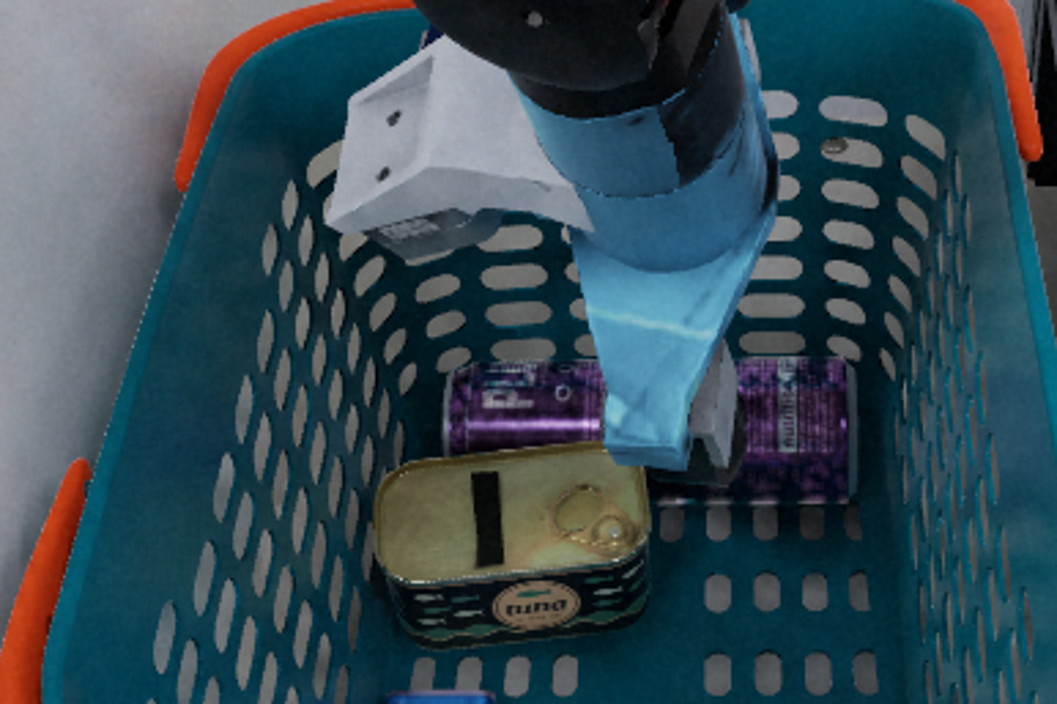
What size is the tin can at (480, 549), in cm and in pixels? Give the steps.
Real size ~ 10.0 cm
Endpoints: (375, 561), (651, 531)
Size in pixels = sqrt((651 - 375)**2 + (561 - 531)**2) = 278 px
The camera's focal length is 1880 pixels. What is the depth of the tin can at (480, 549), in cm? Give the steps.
Depth = focal length * real size / size in pixels = 1880 * 10.0 / 278 = 67.6 cm
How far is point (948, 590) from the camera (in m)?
0.600
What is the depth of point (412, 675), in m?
0.695
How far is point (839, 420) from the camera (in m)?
0.697
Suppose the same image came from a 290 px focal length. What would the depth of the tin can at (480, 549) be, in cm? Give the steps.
Depth = focal length * real size / size in pixels = 290 * 10.0 / 278 = 10.4 cm
